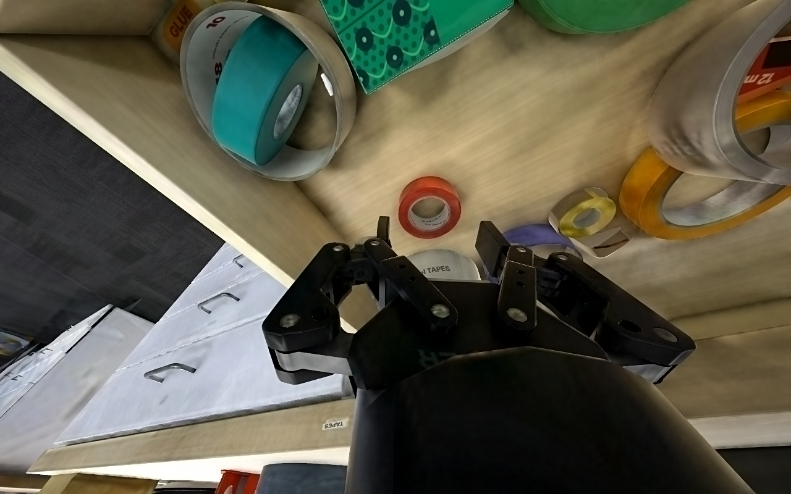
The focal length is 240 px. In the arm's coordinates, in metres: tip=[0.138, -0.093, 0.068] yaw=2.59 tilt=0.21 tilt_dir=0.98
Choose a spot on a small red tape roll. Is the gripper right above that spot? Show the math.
Small red tape roll: at (421, 186)
Where the gripper would land: (428, 194)
Offset right in the picture ≈ -0.009 m
Offset up in the picture ≈ 0.017 m
Picture right, in the arm's axes = (cos(yaw), sin(yaw)) = (cos(2.59), sin(2.59)) = (-0.852, 0.524)
Picture up, in the arm's axes = (-sin(yaw), cos(yaw)) = (-0.524, -0.852)
Move = offset right × picture right + offset up × picture up = -0.009 × (-0.852, 0.524) + 0.017 × (-0.524, -0.852) = (-0.001, -0.019) m
Goal = tip + move = (0.138, -0.093) + (-0.001, -0.019) = (0.137, -0.112) m
Distance to move = √((-0.001)² + (-0.019)²) = 0.019 m
Lined up (within 0.02 m)? 0.019 < 0.02, so yes
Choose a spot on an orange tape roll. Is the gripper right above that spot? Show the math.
Orange tape roll: at (727, 208)
Where the gripper would land: (428, 194)
Offset right in the picture ≈ 0.239 m
Offset up in the picture ≈ 0.010 m (as if seen from straight overhead; perspective puts the point's pixel below the landing spot)
Picture right, in the arm's axes = (cos(yaw), sin(yaw)) = (cos(2.59), sin(2.59)) = (-0.852, 0.524)
Picture up, in the arm's axes = (-sin(yaw), cos(yaw)) = (-0.524, -0.852)
Move = offset right × picture right + offset up × picture up = 0.239 × (-0.852, 0.524) + 0.010 × (-0.524, -0.852) = (-0.209, 0.117) m
Goal = tip + move = (0.138, -0.093) + (-0.209, 0.117) = (-0.071, 0.024) m
Distance to move = √((-0.209)² + 0.117²) = 0.240 m
Lined up (within 0.02 m)? 0.240 ≥ 0.02, so no
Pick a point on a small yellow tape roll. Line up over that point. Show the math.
Small yellow tape roll: at (581, 212)
Where the gripper would land: (428, 194)
Offset right in the picture ≈ 0.141 m
Offset up in the picture ≈ -0.010 m
Picture right, in the arm's axes = (cos(yaw), sin(yaw)) = (cos(2.59), sin(2.59)) = (-0.852, 0.524)
Picture up, in the arm's axes = (-sin(yaw), cos(yaw)) = (-0.524, -0.852)
Move = offset right × picture right + offset up × picture up = 0.141 × (-0.852, 0.524) + (-0.010) × (-0.524, -0.852) = (-0.115, 0.082) m
Goal = tip + move = (0.138, -0.093) + (-0.115, 0.082) = (0.023, -0.011) m
Distance to move = √((-0.115)² + 0.082²) = 0.141 m
Lined up already (within 0.02 m)? 0.141 ≥ 0.02, so no
